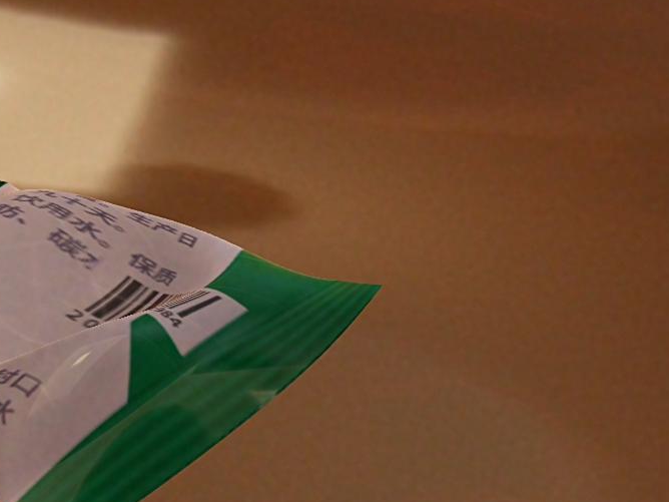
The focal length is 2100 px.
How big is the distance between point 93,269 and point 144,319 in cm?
2.4

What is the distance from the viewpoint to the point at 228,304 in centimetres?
29.5

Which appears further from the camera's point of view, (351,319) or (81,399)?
(351,319)

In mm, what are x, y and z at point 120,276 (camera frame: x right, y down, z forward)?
(-31, 4, 304)

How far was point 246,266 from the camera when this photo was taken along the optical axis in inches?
11.98

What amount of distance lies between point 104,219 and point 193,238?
0.049 ft

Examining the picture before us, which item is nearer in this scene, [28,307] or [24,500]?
[24,500]

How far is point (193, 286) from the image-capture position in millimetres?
298

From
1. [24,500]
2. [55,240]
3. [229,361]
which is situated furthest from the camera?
[55,240]

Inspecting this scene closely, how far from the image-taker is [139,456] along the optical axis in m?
0.275

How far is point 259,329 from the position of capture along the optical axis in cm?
29.5

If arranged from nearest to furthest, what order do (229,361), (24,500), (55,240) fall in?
1. (24,500)
2. (229,361)
3. (55,240)

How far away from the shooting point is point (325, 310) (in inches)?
11.82

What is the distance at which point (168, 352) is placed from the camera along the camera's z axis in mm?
284

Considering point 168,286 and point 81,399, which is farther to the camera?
point 168,286

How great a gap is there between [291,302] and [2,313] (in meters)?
0.041

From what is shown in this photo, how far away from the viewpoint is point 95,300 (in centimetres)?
30.0

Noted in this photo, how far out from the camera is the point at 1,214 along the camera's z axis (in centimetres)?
31.5

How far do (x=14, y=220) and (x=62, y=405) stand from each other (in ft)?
0.163

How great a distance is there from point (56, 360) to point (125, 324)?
1.2 centimetres

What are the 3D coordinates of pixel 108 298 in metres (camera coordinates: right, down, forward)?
(-0.032, 0.007, 0.300)

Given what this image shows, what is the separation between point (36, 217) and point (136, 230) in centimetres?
1.6

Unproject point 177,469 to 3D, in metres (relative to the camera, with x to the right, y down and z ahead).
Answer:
(-0.021, 0.029, 0.277)
